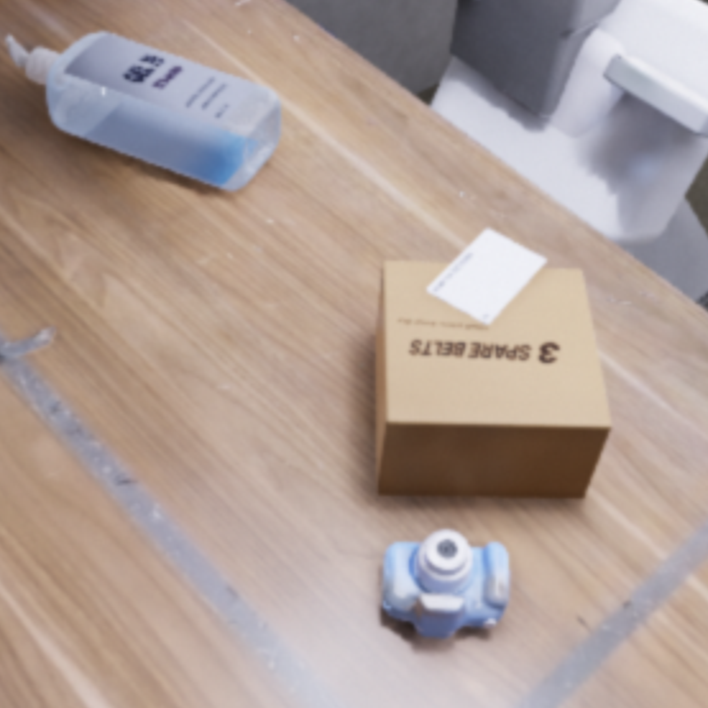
The span of the soap dispenser at (192,123) from edge to edge is 9.7 centimeters.
Measured end to end, the soap dispenser at (192,123) is approximately 19.9 centimeters.
